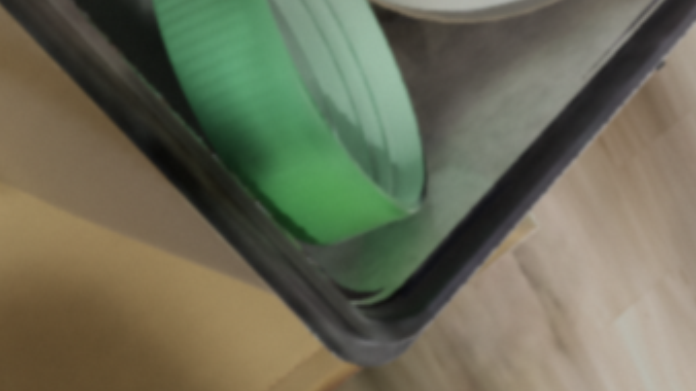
### Tell me which of point <237, 293> and the green lid located at <318, 112> is more distant from the lens. Use a full sentence.
Between point <237, 293> and the green lid located at <318, 112>, the object deeper in the scene is point <237, 293>.

### Between the green lid located at <318, 112> and point <198, 369>, what's the distance? Use a full sentence.
The distance separating the green lid located at <318, 112> and point <198, 369> is roughly 38.1 cm.

### So how far away from us is point <198, 369> in this picture? Use a full sentence.
Seen from the camera, point <198, 369> lies at a depth of 53.5 cm.

